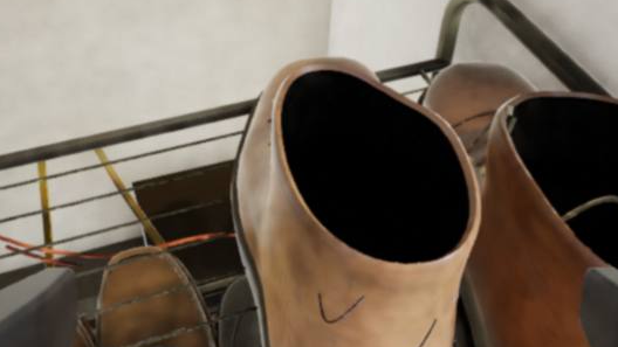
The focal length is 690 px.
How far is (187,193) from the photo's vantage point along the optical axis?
86.5cm

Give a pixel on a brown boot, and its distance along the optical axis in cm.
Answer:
(377,199), 40.5 cm

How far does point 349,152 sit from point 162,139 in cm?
52.3

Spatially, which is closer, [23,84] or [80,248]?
[23,84]

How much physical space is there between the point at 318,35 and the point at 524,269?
632 millimetres

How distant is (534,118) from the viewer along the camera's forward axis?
278 mm

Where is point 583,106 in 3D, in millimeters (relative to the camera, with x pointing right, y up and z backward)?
(108, 26, -276)

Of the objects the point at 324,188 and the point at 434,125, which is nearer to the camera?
the point at 434,125

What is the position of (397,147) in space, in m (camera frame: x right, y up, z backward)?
(0.034, 0.010, -0.272)

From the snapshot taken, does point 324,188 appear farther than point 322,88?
Yes

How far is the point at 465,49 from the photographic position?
1.848ft

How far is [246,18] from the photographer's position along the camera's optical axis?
777mm

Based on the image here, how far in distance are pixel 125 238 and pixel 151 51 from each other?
0.31 meters

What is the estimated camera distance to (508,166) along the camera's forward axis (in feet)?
0.75

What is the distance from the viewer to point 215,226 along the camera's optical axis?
2.919 feet

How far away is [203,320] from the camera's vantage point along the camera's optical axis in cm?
54.0

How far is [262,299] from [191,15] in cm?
45.7

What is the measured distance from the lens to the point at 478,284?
29.4cm
